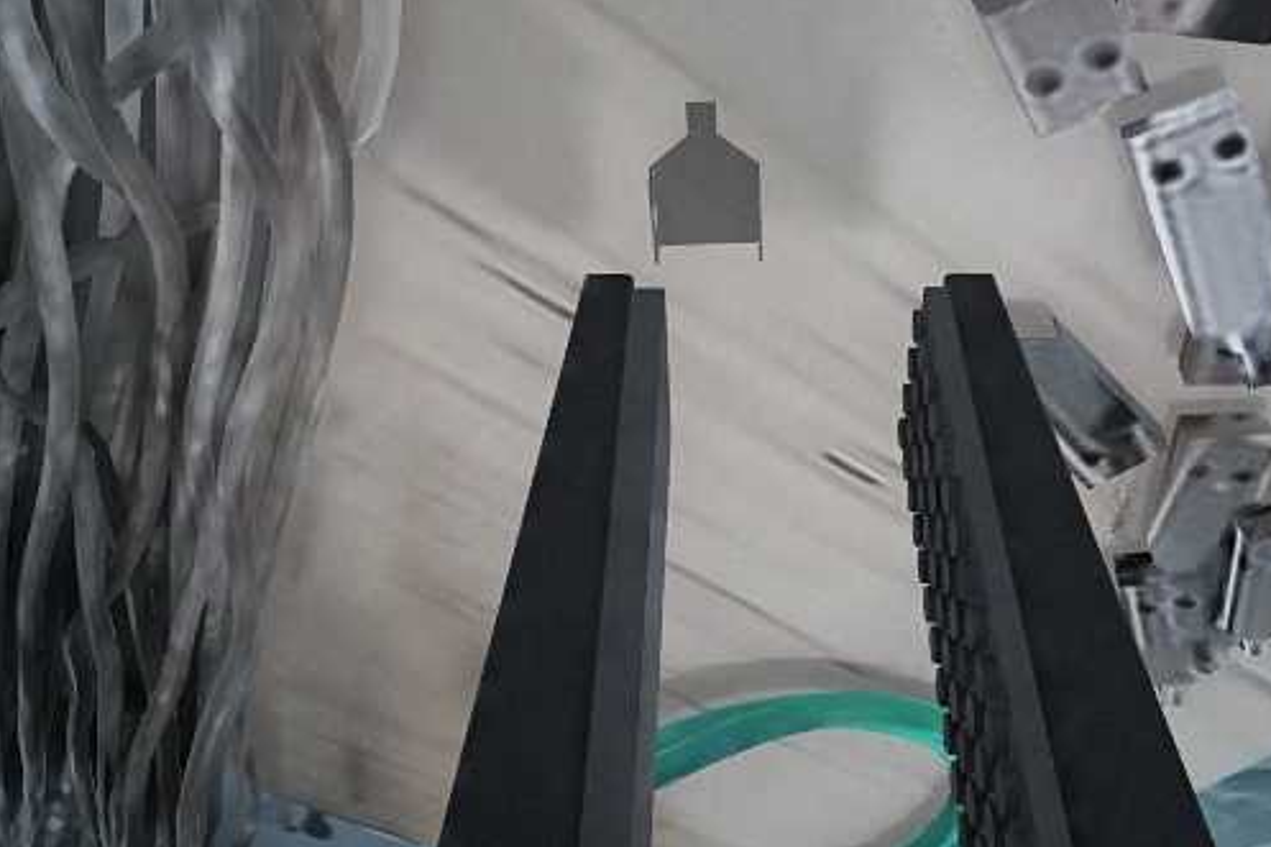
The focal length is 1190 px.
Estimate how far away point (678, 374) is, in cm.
15.4
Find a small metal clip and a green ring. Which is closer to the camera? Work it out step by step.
Small metal clip: at (704, 170), depth: about 13.3 cm
Green ring: at (760, 728), depth: about 18.9 cm
Comparison: 13.3 < 18.9
Answer: small metal clip
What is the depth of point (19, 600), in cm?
16.6
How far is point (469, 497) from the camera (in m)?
0.17
